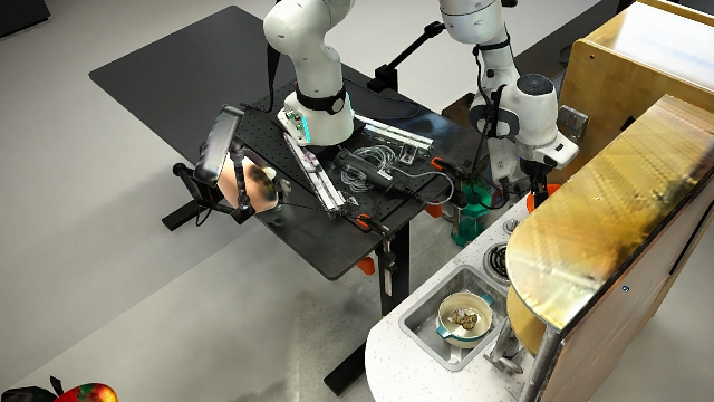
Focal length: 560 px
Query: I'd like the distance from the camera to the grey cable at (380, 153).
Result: It's about 1.44 m away.
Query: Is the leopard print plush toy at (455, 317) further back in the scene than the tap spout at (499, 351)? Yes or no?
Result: yes
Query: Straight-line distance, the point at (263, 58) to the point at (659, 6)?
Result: Best guess: 1.16 m.
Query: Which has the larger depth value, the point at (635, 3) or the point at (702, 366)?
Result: The point at (702, 366) is further.
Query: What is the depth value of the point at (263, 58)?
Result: About 1.85 m from the camera.
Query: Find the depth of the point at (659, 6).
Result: About 1.33 m from the camera.
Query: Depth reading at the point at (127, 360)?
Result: About 1.90 m.
